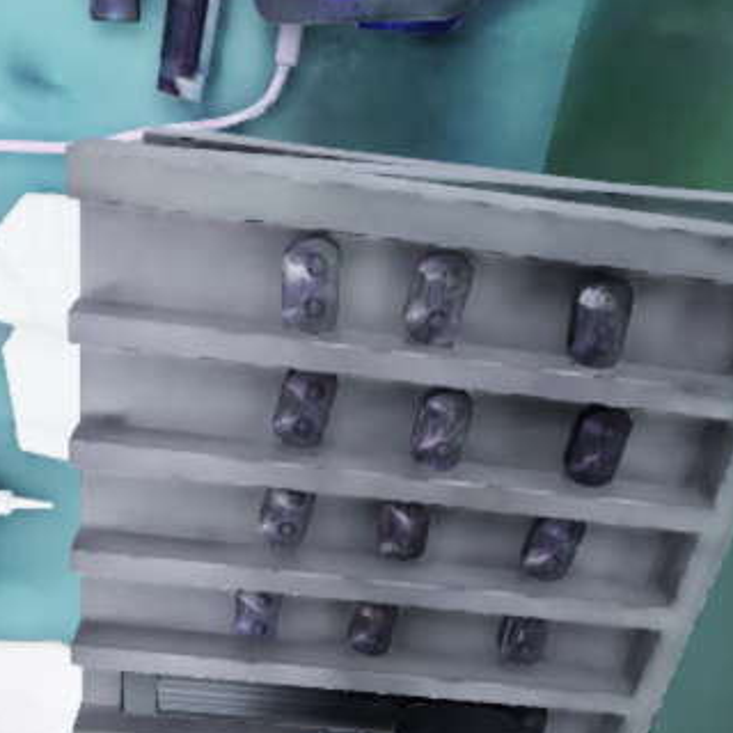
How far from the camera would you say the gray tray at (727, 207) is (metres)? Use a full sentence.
From where the picture was taken, the gray tray at (727, 207) is about 0.200 metres away.
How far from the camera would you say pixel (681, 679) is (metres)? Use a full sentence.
From where the picture was taken, pixel (681, 679) is about 0.490 metres away.
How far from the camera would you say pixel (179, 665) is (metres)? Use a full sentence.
From where the picture was taken, pixel (179, 665) is about 0.214 metres away.
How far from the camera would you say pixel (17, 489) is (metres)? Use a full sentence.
From where the picture was taken, pixel (17, 489) is about 0.417 metres away.
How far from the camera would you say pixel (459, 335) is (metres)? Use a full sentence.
From where the picture was taken, pixel (459, 335) is about 0.197 metres away.
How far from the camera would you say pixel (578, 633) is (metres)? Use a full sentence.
From where the picture was taken, pixel (578, 633) is about 0.233 metres away.
